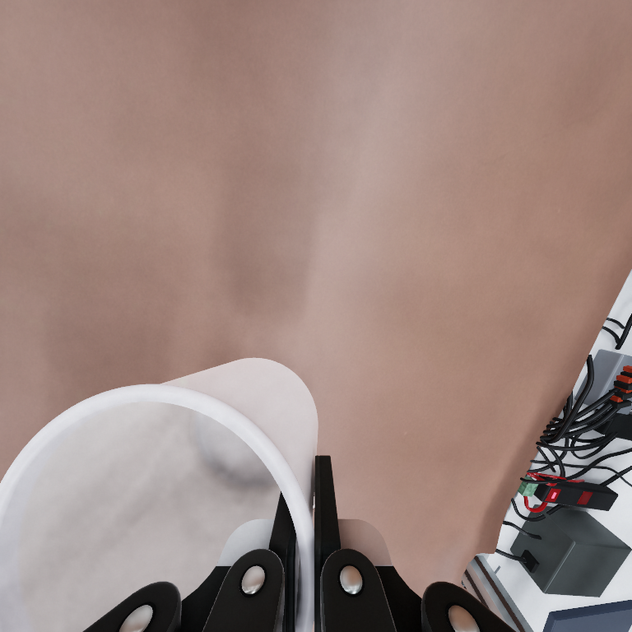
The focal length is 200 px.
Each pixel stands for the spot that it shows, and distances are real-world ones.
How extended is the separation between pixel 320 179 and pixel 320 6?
0.151m

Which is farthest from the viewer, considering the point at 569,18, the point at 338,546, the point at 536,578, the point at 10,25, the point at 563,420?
the point at 536,578

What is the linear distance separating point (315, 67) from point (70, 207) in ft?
0.952

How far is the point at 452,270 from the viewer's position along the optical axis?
254 millimetres

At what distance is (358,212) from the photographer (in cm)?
23.1

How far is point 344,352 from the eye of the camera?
26.3 cm

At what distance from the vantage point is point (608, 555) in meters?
0.316

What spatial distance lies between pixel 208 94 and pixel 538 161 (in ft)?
1.245

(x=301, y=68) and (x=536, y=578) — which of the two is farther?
(x=536, y=578)

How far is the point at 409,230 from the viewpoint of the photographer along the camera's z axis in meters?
0.240

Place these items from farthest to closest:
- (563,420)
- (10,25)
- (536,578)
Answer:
(536,578) → (563,420) → (10,25)

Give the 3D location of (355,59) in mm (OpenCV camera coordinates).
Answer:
(40, -263, 203)

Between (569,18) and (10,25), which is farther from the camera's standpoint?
(569,18)

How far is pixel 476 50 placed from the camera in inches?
8.30

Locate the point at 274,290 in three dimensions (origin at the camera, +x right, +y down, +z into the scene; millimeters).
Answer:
(-50, -31, 239)

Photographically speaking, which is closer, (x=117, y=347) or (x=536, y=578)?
(x=117, y=347)

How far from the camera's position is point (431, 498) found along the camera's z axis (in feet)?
1.067

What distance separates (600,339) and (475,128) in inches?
14.28

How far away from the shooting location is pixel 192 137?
0.203 metres

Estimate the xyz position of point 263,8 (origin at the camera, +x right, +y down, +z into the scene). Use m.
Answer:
(-0.050, -0.293, 0.188)

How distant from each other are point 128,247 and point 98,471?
0.227 m

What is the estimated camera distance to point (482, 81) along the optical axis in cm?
21.7

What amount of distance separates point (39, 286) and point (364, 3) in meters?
0.446
